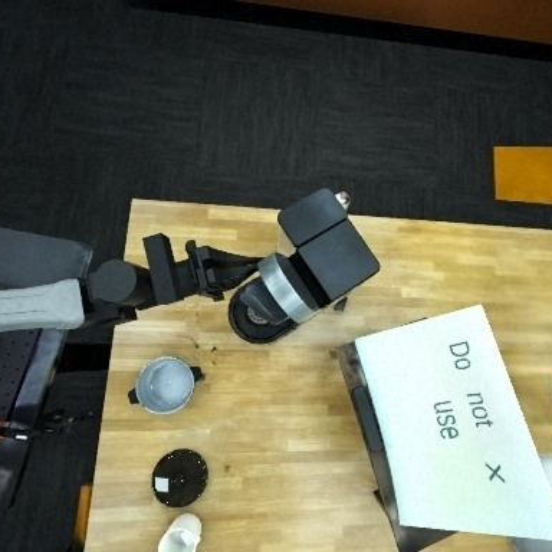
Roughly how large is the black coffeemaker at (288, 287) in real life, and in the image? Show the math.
Actual size ≈ 29.3 cm
Edges: (231, 325), (363, 239)
Size in pixels = sqrt((363 - 231)^2 + (325 - 239)^2) = 158 px
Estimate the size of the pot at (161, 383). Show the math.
Actual size ≈ 12.5 cm
Edges: (141, 371), (189, 399)
Size in pixels = sqrt((189 - 141)^2 + (399 - 371)^2) = 56 px
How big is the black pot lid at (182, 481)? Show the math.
Actual size ≈ 12.1 cm
Edges: (161, 460), (198, 497)
Size in pixels = sqrt((198 - 161)^2 + (497 - 460)^2) = 52 px
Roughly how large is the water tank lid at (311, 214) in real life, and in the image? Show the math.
Actual size ≈ 12.2 cm
Edges: (284, 231), (338, 199)
Size in pixels = sqrt((338 - 284)^2 + (231 - 199)^2) = 63 px
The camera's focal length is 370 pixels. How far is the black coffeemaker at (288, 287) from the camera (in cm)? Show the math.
Distance from the camera = focal length * actual size / size in pixels = 370 * 29.3 / 158 = 68.6 cm
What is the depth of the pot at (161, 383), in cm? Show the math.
Distance from the camera = focal length * actual size / size in pixels = 370 * 12.5 / 56 = 82.6 cm
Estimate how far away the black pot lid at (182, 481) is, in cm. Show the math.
Distance from the camera = focal length * actual size / size in pixels = 370 * 12.1 / 52 = 86.1 cm
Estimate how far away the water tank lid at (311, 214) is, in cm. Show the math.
Distance from the camera = focal length * actual size / size in pixels = 370 * 12.2 / 63 = 71.7 cm
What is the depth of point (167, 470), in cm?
83.3
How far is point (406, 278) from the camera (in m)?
1.026
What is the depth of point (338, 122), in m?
1.894
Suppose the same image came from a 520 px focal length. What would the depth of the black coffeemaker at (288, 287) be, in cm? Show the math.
Distance from the camera = focal length * actual size / size in pixels = 520 * 29.3 / 158 = 96.4 cm
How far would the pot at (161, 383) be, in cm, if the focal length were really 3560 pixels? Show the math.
Distance from the camera = focal length * actual size / size in pixels = 3560 * 12.5 / 56 = 794.6 cm
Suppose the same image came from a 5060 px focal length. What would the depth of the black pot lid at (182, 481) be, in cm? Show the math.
Distance from the camera = focal length * actual size / size in pixels = 5060 * 12.1 / 52 = 1177.4 cm
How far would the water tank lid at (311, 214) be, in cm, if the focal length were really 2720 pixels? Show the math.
Distance from the camera = focal length * actual size / size in pixels = 2720 * 12.2 / 63 = 526.7 cm
